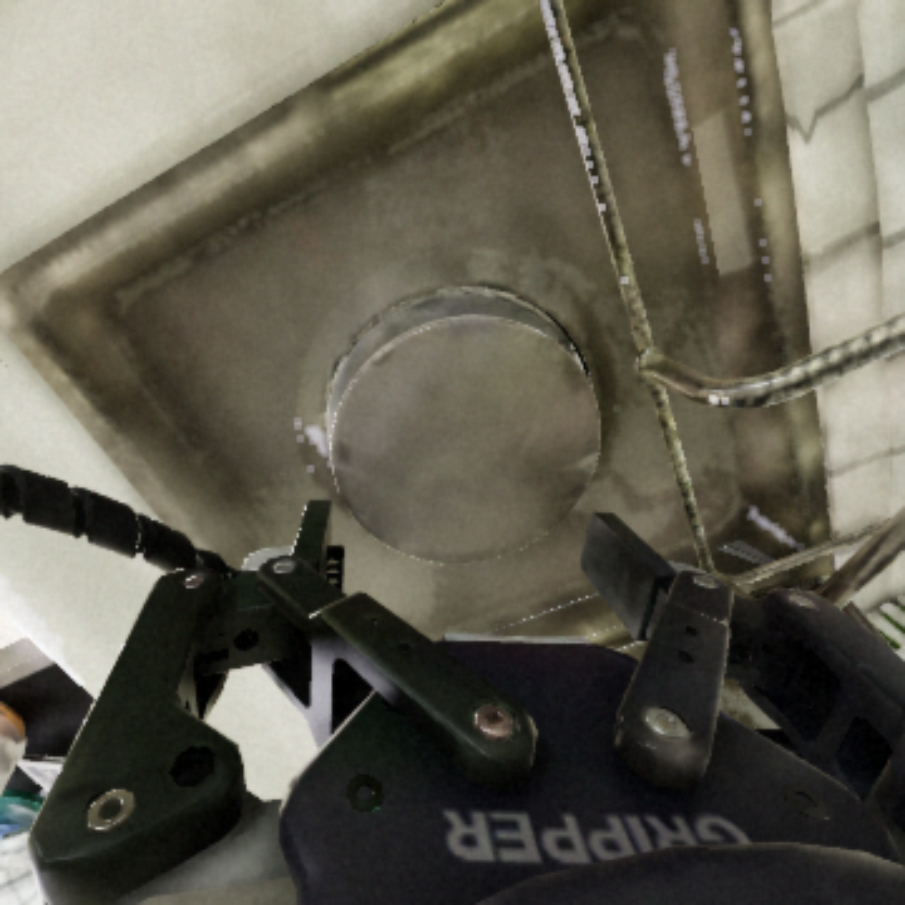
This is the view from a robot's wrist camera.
For the fingers to point straight at the spot at (622, 51), how much horizontal and vertical travel is needed?
Right: 4.4 cm and up: 14.0 cm.
For the fingers to point straight at the spot at (320, 162), how much horizontal and vertical travel is needed?
Left: 4.2 cm and up: 11.1 cm.
For the fingers to point straight at the spot at (687, 137), how much horizontal and vertical travel is needed?
Right: 6.7 cm and up: 11.9 cm.
